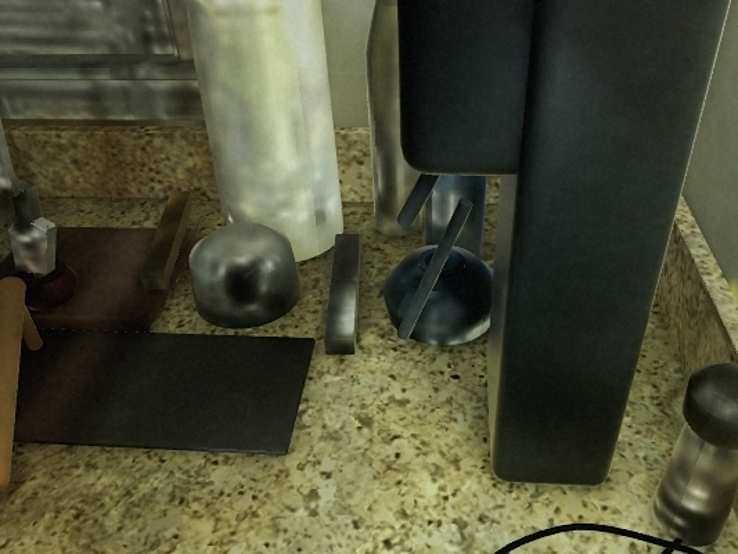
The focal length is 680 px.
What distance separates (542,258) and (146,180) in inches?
27.01

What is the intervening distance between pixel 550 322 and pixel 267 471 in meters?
0.281

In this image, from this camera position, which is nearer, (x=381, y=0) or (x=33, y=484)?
(x=33, y=484)

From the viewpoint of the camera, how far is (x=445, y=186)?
74.0 centimetres

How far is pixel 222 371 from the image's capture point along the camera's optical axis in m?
0.671

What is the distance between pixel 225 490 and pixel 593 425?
0.300 meters

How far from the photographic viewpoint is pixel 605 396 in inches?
18.89

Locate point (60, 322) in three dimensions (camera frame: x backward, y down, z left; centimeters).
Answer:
(-73.7, 4.8, 32.8)

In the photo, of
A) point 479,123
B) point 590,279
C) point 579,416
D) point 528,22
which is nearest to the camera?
point 528,22

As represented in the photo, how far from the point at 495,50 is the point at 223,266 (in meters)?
0.425

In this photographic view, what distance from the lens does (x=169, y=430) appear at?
0.615m

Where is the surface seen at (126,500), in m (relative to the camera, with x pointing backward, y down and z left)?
(-0.566, 0.183, 0.198)

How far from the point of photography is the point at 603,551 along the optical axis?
506 millimetres

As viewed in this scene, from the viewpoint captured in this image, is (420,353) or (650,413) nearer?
(650,413)

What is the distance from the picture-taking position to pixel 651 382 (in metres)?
0.640

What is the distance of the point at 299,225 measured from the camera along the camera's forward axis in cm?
79.9

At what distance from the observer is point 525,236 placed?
1.345ft
